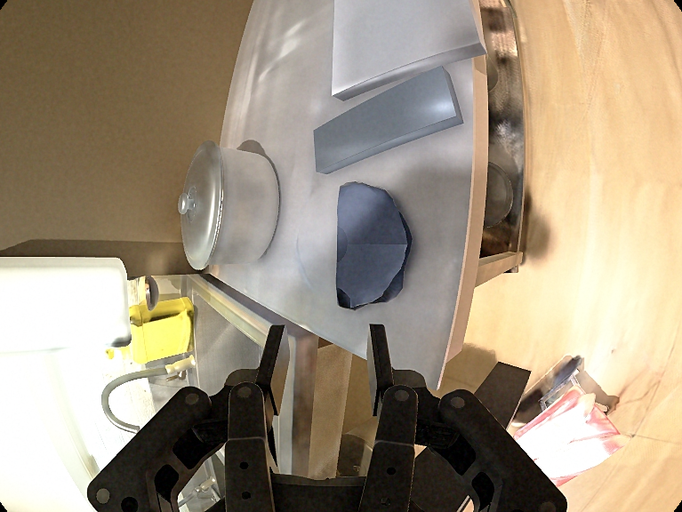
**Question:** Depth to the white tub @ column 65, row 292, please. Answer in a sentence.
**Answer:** Its depth is about 28.0 cm.

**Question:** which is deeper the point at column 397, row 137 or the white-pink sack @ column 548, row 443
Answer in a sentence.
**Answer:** I'd go with the white-pink sack @ column 548, row 443.

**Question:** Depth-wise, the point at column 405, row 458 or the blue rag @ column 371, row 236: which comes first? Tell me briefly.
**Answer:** The point at column 405, row 458.

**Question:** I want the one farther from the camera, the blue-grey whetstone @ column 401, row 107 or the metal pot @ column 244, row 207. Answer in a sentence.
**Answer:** My answer is the metal pot.

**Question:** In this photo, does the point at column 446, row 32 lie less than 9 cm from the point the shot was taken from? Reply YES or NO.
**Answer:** NO

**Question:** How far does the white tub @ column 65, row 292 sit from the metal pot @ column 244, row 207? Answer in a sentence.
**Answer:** The distance is about 30.8 cm.

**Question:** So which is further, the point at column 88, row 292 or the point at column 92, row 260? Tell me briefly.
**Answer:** The point at column 92, row 260, I'd say.

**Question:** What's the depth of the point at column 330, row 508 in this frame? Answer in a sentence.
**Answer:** It's roughly 5.4 cm from the lens.

